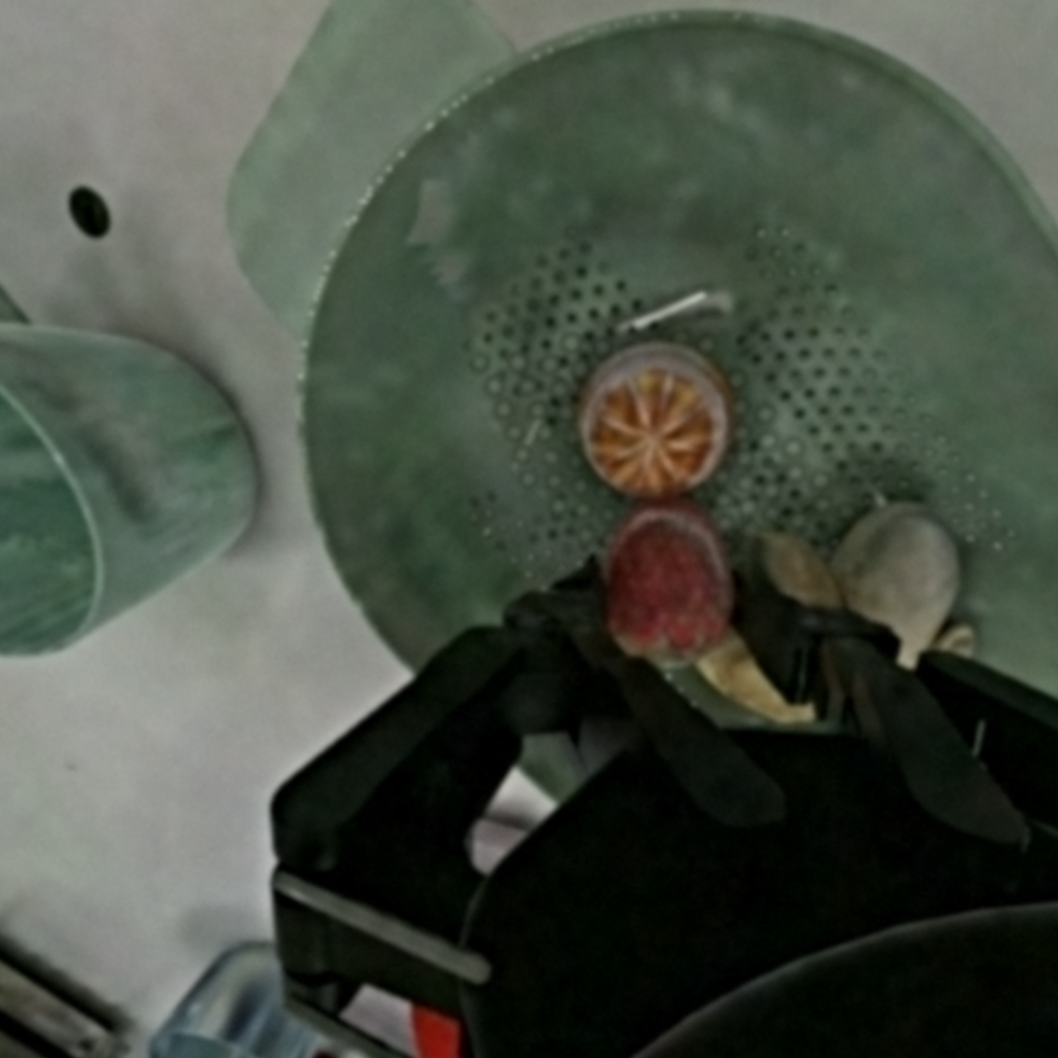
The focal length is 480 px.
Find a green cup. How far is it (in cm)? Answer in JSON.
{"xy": [134, 466], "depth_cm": 17.2}
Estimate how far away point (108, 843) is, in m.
0.363
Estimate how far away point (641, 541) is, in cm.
16.4
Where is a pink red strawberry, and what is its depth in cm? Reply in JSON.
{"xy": [692, 600], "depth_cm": 15.7}
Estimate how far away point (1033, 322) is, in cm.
10.4
